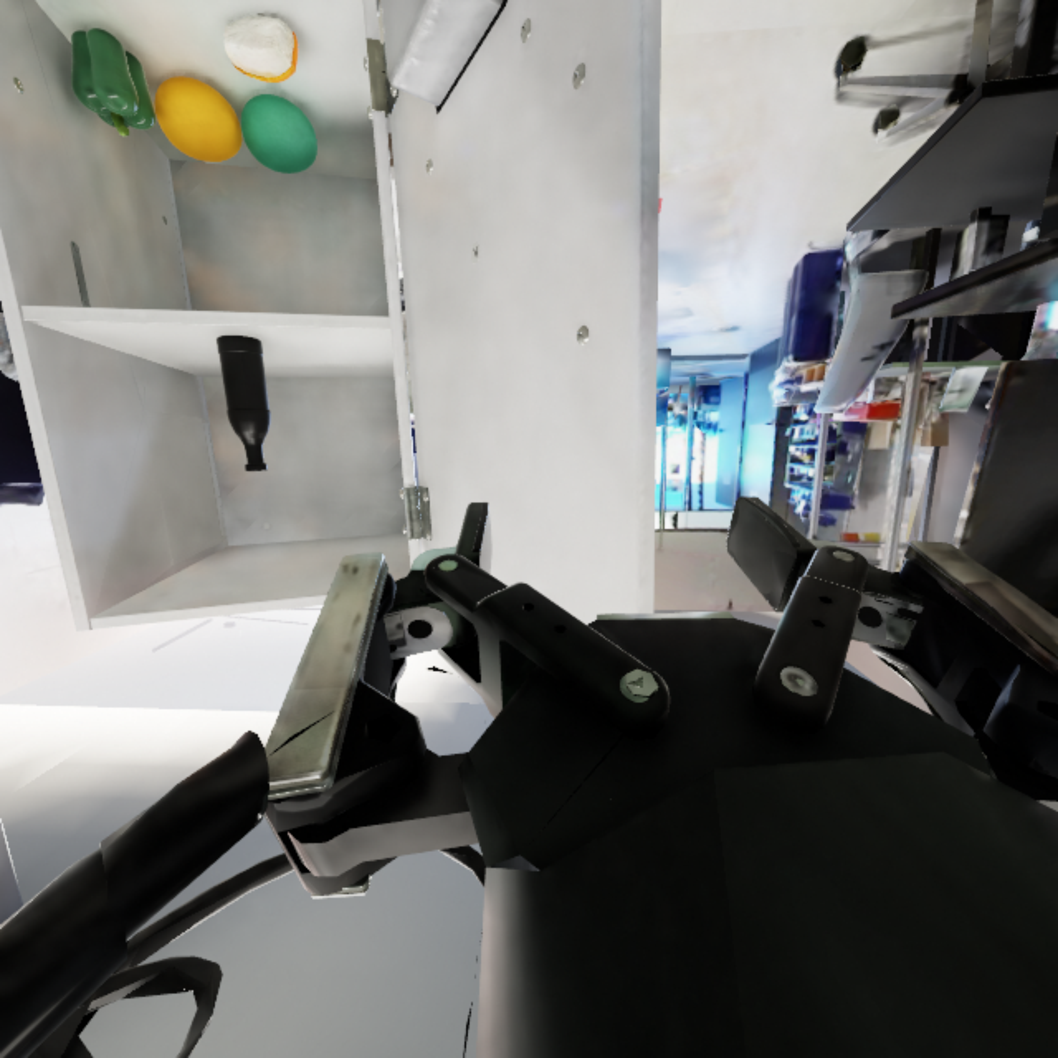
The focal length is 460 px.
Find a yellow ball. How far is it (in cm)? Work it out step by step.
Pixel: (195, 106)
Edge pixels: (173, 144), (222, 96)
Apparent span = sqrt((222 - 173)^2 + (144 - 96)^2) = 69 px
Physical span ≈ 6.3 cm
Distance from the camera = focal length * physical span / apparent span = 460 * 6.3 / 69 = 42.0 cm
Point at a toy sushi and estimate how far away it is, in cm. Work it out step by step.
Pixel: (270, 38)
Edge pixels: (224, 48), (297, 48)
Apparent span = 297 - 224 = 73 px
Physical span ≈ 5.5 cm
Distance from the camera = focal length * physical span / apparent span = 460 * 5.5 / 73 = 34.7 cm
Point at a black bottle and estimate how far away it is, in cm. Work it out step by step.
Pixel: (245, 387)
Edge pixels: (238, 335), (254, 470)
Apparent span = sqrt((254 - 238)^2 + (470 - 335)^2) = 136 px
Physical span ≈ 10.6 cm
Distance from the camera = focal length * physical span / apparent span = 460 * 10.6 / 136 = 35.9 cm
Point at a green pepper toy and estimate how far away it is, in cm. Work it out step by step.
Pixel: (104, 80)
Edge pixels: (72, 90), (143, 71)
Apparent span = sqrt((143 - 72)^2 + (90 - 71)^2) = 73 px
Physical span ≈ 5.7 cm
Distance from the camera = focal length * physical span / apparent span = 460 * 5.7 / 73 = 35.9 cm
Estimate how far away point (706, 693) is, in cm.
8.0
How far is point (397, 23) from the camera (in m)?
0.242
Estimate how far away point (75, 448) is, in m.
0.348
